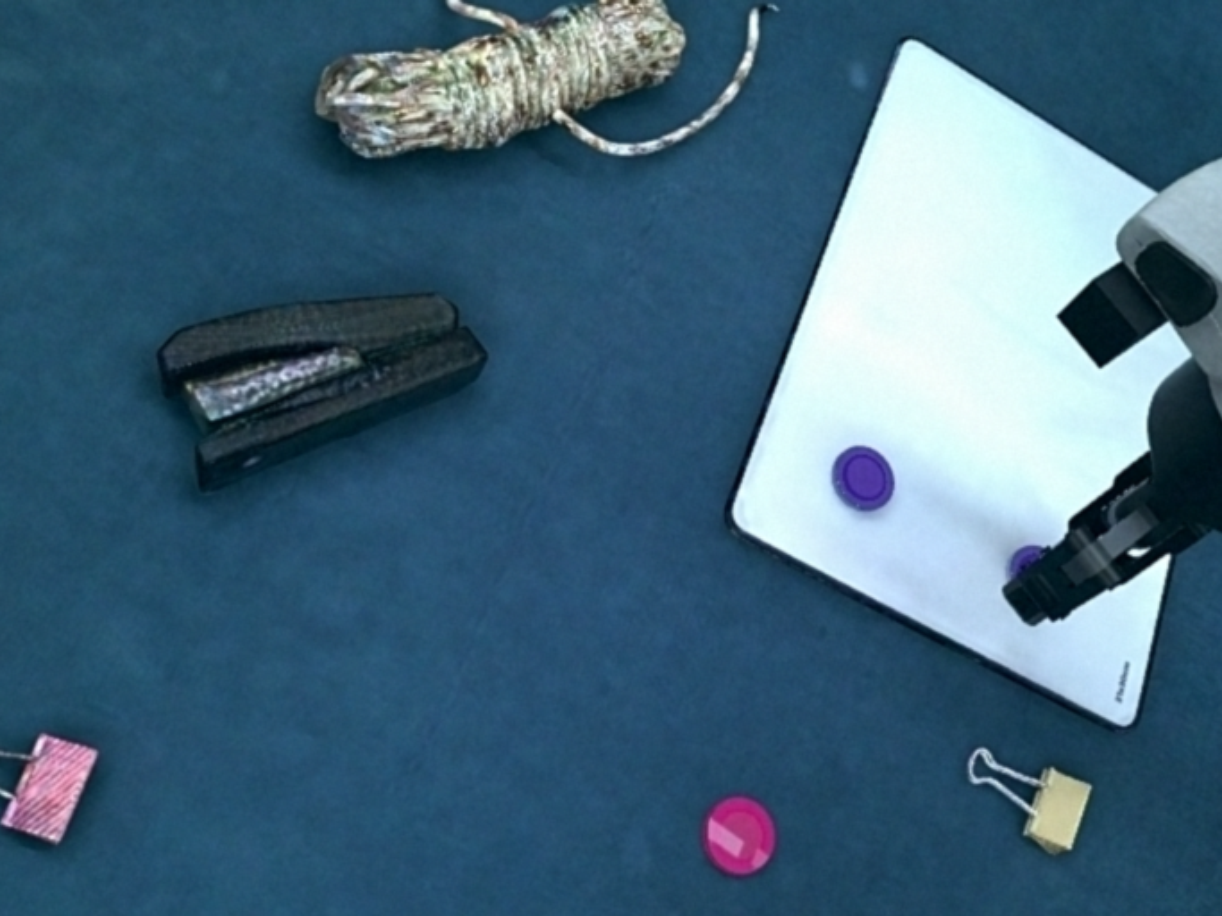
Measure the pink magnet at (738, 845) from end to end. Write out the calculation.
Actual size ~ 3.1 cm
Edges: (738, 797), (738, 874)
Apparent size = 874 - 797 = 77 px
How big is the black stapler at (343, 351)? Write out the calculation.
Actual size ~ 11.1 cm
Edges: (191, 413), (454, 306)
Apparent size = sqrt((454 - 191)**2 + (413 - 306)**2) = 284 px
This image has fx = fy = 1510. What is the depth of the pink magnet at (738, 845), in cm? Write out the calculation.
Depth = focal length * actual size / apparent size = 1510 * 3.1 / 77 = 60.8 cm
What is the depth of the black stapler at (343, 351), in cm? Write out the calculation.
Depth = focal length * actual size / apparent size = 1510 * 11.1 / 284 = 59.0 cm
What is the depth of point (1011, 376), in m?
0.744
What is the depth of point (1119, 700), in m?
0.713
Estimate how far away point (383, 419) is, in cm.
60.5
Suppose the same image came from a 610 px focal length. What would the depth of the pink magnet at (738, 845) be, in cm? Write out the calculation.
Depth = focal length * actual size / apparent size = 610 * 3.1 / 77 = 24.6 cm
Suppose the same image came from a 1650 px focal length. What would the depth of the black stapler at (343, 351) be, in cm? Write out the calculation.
Depth = focal length * actual size / apparent size = 1650 * 11.1 / 284 = 64.5 cm
